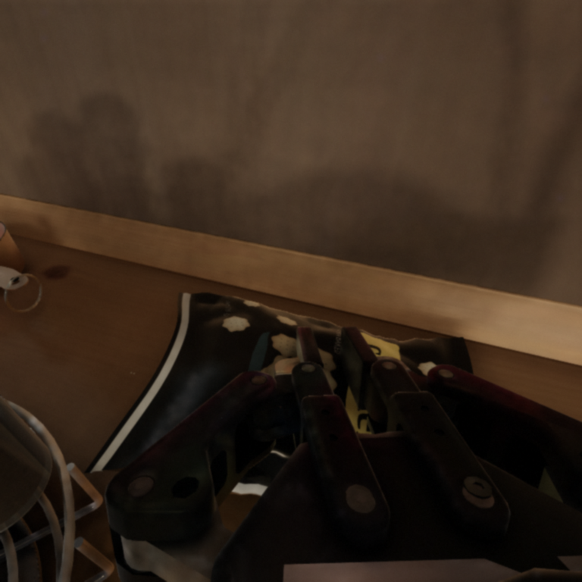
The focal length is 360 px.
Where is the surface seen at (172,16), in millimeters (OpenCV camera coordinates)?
(-61, -142, 184)

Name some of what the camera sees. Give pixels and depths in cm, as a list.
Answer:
- spice rack (14, 561): 13.4 cm

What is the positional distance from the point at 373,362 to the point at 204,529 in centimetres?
8.1

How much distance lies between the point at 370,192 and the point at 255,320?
0.10 m

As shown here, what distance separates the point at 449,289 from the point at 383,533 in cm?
17.5

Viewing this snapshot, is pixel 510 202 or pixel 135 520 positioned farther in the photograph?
pixel 510 202

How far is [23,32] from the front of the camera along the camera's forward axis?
0.22 m

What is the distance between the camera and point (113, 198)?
269 mm

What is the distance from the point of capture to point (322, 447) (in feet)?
0.27

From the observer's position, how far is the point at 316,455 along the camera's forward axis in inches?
3.27

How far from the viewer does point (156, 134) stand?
226mm

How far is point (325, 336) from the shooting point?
0.18 meters

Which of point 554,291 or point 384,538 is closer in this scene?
point 384,538

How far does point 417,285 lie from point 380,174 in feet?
0.24

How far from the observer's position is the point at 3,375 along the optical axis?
21.5 centimetres

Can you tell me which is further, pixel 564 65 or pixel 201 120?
pixel 201 120

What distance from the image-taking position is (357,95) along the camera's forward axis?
176 millimetres

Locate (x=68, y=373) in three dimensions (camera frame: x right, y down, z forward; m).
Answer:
(-0.135, 0.050, 0.217)
